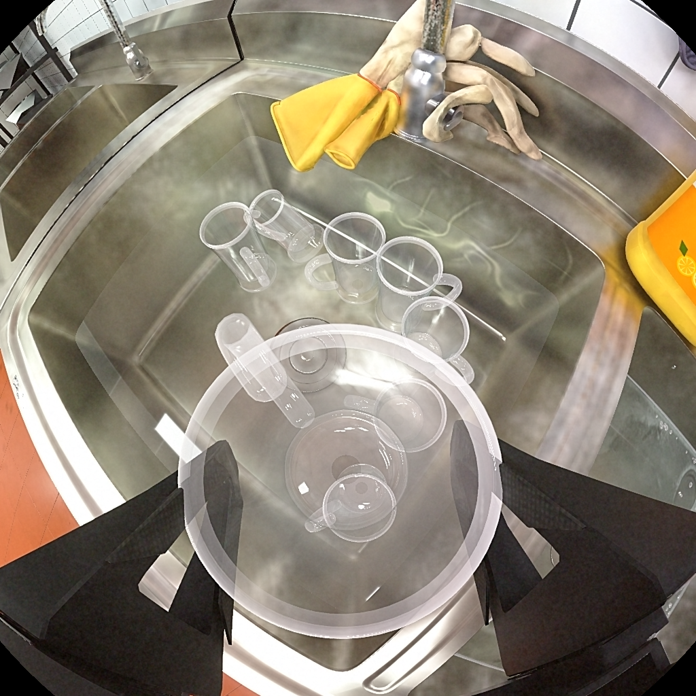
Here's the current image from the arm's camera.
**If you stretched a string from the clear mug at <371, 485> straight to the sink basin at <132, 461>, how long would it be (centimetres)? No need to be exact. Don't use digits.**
twenty-four centimetres

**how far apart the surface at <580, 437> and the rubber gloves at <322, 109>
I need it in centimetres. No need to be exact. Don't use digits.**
thirty-eight centimetres

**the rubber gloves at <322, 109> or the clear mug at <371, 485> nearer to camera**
the clear mug

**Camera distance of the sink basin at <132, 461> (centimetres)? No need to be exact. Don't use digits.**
twenty-four centimetres

